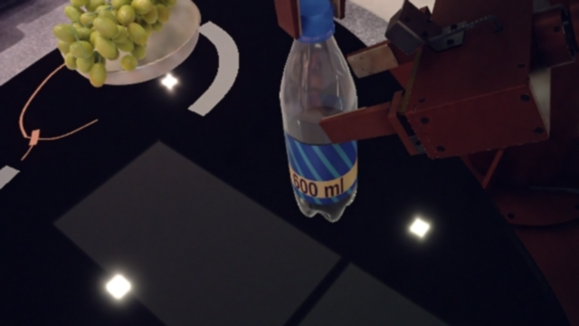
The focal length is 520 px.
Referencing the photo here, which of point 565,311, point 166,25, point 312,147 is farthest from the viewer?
point 166,25

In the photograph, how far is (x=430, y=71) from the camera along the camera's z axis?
0.343m

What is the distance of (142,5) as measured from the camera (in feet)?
2.150

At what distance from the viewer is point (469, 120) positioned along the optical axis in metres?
0.312

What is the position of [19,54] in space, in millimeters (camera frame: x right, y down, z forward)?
(-760, -304, 1465)

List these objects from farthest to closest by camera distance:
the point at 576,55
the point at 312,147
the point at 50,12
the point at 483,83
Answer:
1. the point at 50,12
2. the point at 576,55
3. the point at 312,147
4. the point at 483,83

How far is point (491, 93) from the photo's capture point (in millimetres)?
293

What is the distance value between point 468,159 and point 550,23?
43.8 cm

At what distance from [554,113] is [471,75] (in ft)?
1.114

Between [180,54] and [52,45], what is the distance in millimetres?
962

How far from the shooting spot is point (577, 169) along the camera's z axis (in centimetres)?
68.1

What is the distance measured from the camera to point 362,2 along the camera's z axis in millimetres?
1488

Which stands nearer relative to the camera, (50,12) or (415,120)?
(415,120)

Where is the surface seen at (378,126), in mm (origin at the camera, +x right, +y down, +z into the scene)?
(64, -26, 373)

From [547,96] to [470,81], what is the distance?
0.052 metres

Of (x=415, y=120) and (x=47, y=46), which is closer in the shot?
(x=415, y=120)

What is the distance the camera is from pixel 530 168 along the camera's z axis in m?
0.666

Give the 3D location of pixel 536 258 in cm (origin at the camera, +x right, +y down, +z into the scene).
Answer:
(30.1, 11.6, 63.5)

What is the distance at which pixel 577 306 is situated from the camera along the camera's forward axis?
0.590 metres

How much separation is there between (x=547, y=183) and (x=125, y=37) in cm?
57.7

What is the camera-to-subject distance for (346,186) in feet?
1.573

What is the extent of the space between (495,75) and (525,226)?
0.421 metres

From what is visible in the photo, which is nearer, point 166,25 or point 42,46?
point 166,25
